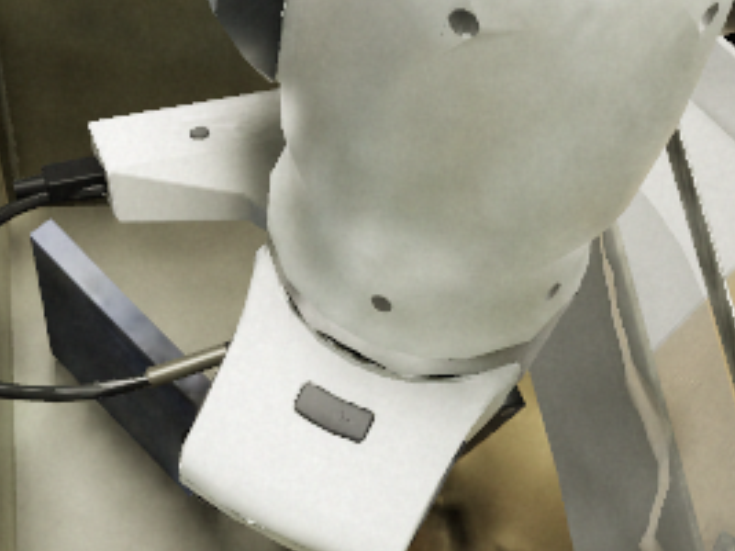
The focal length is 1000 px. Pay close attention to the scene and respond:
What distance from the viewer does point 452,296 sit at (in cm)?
23.4

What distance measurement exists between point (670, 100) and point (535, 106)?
0.030m

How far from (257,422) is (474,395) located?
5.7 cm

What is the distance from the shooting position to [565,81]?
0.174 m

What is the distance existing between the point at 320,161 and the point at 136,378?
0.390 ft

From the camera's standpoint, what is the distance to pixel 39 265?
0.483m

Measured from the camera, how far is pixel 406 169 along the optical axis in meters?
0.195

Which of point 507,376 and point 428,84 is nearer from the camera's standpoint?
point 428,84

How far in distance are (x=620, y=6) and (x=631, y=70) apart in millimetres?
14

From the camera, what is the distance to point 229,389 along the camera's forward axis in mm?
259

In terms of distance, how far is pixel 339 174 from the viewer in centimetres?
20.9

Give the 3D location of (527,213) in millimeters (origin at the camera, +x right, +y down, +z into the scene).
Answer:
(32, -12, 201)

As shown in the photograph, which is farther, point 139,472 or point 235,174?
point 139,472

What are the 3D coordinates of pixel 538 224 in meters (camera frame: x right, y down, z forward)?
(0.035, -0.010, 0.205)

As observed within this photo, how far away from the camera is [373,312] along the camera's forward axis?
24.2 cm

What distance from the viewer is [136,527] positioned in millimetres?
576

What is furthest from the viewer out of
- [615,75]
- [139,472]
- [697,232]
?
[139,472]
